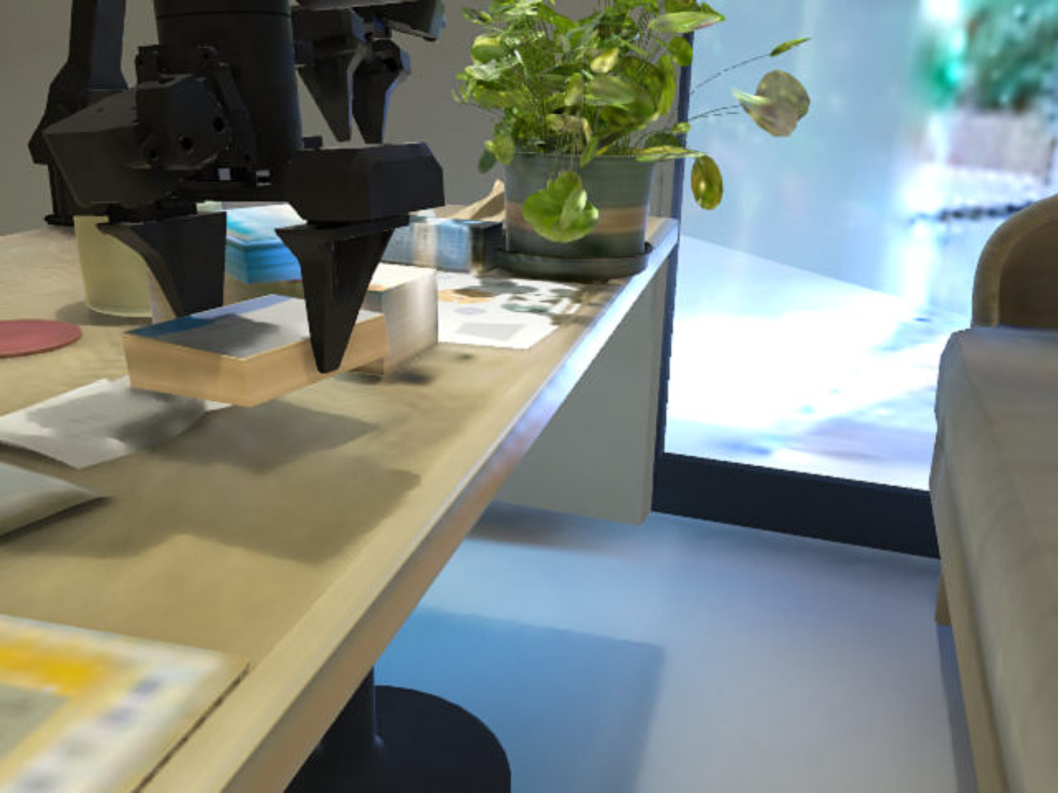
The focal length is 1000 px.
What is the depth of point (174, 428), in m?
0.487
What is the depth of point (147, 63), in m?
0.425
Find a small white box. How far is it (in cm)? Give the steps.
Pixel: (247, 356)
Endpoints: (130, 383), (385, 319)
Span in the image = sqrt((385 - 130)^2 + (383 - 319)^2) = 263 px
True span ≈ 12.1 cm
Distance = focal length * true span / span in the image = 1000 * 12.1 / 263 = 46.0 cm
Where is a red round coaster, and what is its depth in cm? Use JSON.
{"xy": [33, 336], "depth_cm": 63.7}
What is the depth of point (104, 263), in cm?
68.3
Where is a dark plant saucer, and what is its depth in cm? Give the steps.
Pixel: (528, 263)
Endpoints: (498, 255), (647, 262)
Span in the image = sqrt((647 - 498)^2 + (262 - 255)^2) = 149 px
True span ≈ 13.5 cm
Distance = focal length * true span / span in the image = 1000 * 13.5 / 149 = 90.6 cm
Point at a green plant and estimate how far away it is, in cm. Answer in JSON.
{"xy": [582, 207], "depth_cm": 70.5}
